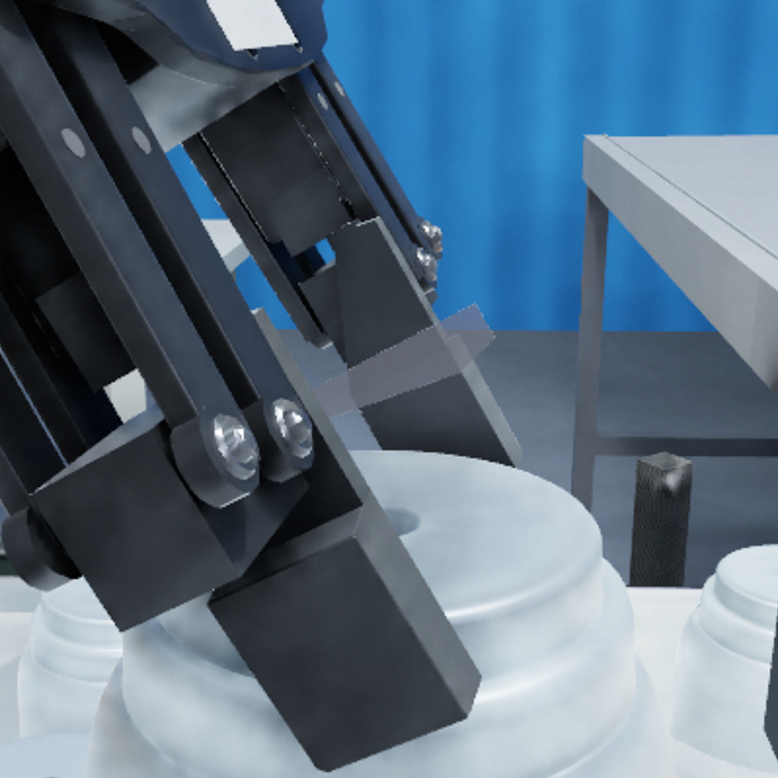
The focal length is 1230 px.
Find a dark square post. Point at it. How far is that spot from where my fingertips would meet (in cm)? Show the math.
Where the fingertips would meet: at (377, 674), depth ≈ 10.9 cm
Dark square post: at (654, 494), depth ≈ 113.6 cm
Ahead = object depth - fingertip depth = 113.6 - 10.9 = 102.7 cm
Right of the fingertips ≈ 24.8 cm
Down from the fingertips ≈ 0.6 cm
Distance = sqrt(ahead^2 + right^2 + down^2) = sqrt(102.7^2 + 24.8^2 + 0.6^2) = 105.7 cm
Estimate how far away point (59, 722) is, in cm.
36.2
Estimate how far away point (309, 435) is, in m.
0.096
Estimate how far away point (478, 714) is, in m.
0.115
